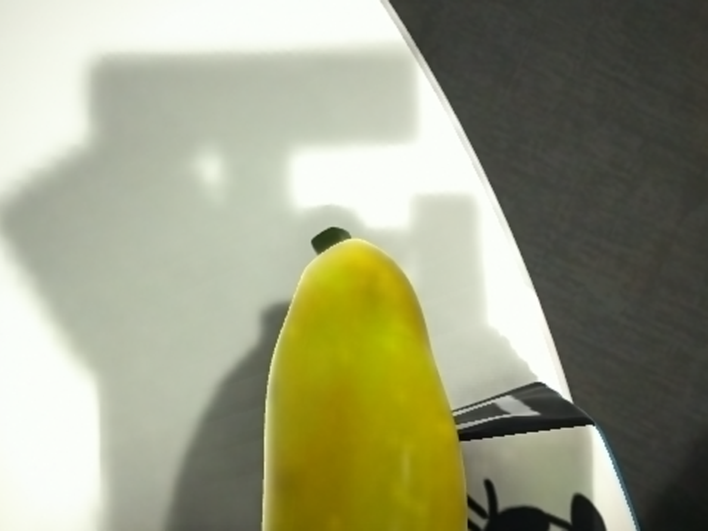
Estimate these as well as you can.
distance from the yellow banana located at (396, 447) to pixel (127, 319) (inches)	5.6
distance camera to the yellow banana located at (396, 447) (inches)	5.4
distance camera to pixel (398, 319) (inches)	6.1
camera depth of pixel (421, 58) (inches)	10.1
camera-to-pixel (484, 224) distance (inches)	10.0
